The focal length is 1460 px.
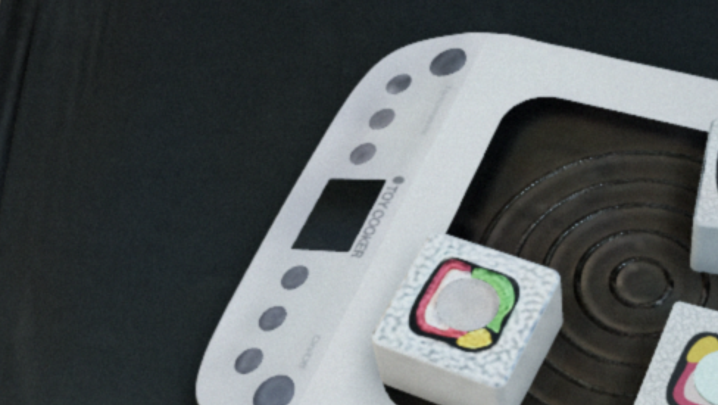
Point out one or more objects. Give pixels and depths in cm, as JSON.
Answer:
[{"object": "small white block", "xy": [465, 292], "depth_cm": 36.7}]

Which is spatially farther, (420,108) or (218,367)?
(420,108)

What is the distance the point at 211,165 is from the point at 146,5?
0.08 metres

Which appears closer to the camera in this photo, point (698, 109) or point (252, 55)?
point (698, 109)

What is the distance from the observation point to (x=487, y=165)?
419 mm

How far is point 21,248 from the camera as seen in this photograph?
46.8 cm

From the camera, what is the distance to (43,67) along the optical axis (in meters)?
0.52

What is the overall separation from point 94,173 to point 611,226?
0.587 feet

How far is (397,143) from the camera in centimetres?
43.2

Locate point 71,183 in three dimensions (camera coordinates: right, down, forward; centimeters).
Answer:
(-9.4, -0.6, 48.3)

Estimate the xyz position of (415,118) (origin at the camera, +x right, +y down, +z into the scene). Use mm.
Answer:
(17, -25, 436)

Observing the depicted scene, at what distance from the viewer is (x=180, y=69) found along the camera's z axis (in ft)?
1.67

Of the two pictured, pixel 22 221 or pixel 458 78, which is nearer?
pixel 458 78

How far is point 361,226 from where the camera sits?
41.3cm

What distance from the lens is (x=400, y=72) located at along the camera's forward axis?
45.5 centimetres

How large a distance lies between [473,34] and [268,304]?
0.361 ft

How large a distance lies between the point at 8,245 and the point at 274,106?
0.321ft

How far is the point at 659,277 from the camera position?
386 millimetres
